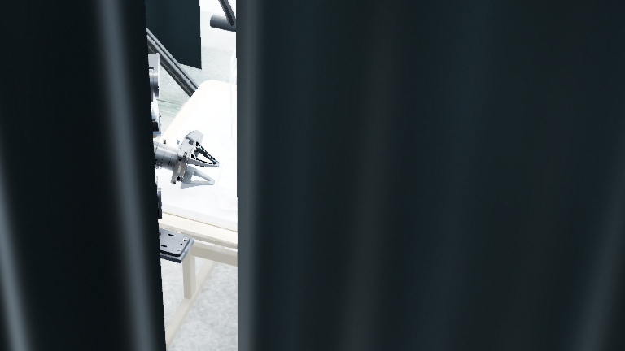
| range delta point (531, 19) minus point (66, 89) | -0.8 feet |
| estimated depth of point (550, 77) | 4.2 feet |
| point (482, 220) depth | 4.7 feet |
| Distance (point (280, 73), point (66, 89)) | 1.0 feet |
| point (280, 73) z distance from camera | 4.4 feet |
